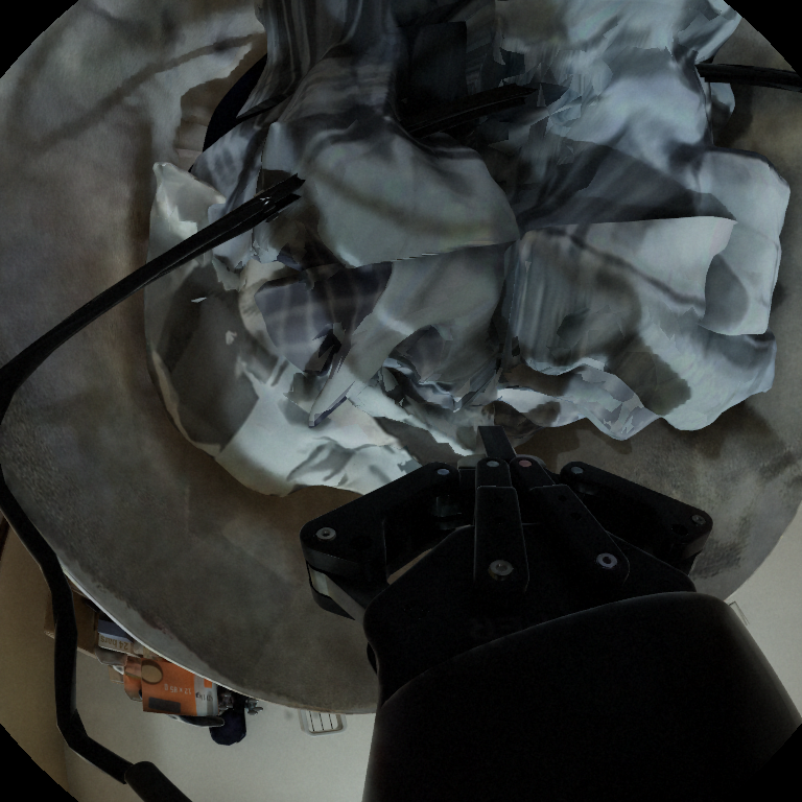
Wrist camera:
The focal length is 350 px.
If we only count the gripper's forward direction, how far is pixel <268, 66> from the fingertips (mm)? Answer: Along where the gripper points, the separation between its tips and pixel <268, 66> is 13 mm.
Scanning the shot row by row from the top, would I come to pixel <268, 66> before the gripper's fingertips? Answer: Yes.
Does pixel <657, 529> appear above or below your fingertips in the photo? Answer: In the photo, pixel <657, 529> is below the fingertips.
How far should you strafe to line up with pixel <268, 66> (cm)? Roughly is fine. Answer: To be in line with pixel <268, 66>, the fingertips should slide 12 cm to the left.
